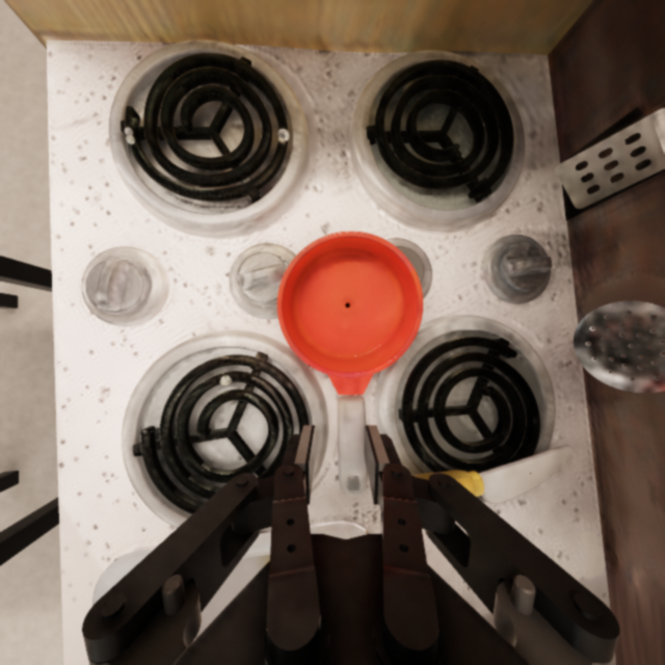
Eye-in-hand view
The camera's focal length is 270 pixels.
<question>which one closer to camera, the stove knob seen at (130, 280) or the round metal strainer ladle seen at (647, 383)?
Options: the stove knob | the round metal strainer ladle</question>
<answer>the round metal strainer ladle</answer>
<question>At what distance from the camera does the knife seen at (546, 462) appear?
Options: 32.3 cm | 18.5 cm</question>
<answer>18.5 cm</answer>
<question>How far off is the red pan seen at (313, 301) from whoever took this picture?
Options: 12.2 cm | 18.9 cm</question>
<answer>18.9 cm</answer>
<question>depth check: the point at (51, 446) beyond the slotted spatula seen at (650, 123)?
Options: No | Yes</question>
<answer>Yes</answer>
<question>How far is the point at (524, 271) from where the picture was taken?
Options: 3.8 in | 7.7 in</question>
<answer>7.7 in</answer>
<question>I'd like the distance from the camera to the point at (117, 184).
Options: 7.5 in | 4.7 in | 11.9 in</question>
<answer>7.5 in</answer>
